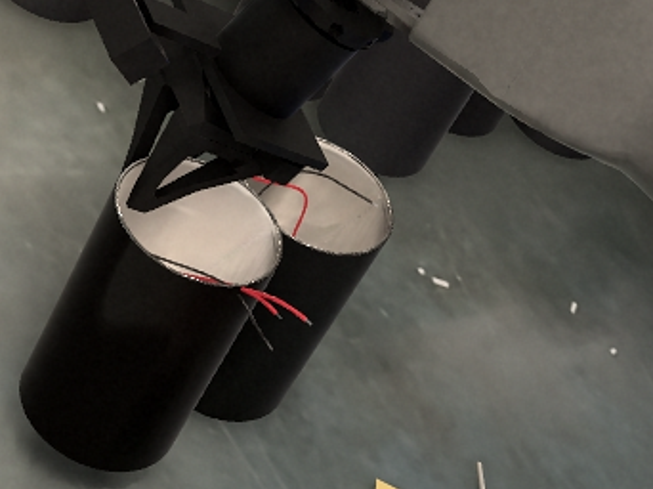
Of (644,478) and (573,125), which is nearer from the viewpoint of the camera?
(573,125)

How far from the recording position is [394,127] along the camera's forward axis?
1.420 meters

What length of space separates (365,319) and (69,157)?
0.222m

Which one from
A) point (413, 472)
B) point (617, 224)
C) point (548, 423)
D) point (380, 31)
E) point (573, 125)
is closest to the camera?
point (573, 125)

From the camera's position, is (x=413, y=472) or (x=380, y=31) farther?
(x=413, y=472)

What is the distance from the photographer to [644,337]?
4.780 ft

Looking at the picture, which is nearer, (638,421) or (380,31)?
(380,31)

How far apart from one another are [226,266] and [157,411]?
3.55 inches

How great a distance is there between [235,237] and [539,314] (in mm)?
372

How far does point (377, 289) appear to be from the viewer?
1370 millimetres

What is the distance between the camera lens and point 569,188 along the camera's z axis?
1540 millimetres

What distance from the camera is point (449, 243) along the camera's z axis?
1.435 meters

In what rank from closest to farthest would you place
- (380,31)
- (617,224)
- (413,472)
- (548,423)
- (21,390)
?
(380,31) → (21,390) → (413,472) → (548,423) → (617,224)

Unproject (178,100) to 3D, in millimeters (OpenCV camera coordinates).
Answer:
(-76, -74, 1043)

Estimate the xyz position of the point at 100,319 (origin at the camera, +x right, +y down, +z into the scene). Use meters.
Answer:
(-0.118, 0.039, 1.063)

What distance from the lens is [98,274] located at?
1.057 meters

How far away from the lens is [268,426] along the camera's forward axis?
1.242m

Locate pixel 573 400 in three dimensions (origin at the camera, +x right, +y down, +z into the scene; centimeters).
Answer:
(16.7, 10.5, 137.9)

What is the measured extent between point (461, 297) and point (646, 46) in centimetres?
49.7

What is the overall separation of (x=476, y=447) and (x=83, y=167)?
31.3cm

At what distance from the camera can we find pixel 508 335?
54.95 inches

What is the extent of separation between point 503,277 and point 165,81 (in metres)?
0.450

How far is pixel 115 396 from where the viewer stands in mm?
1085
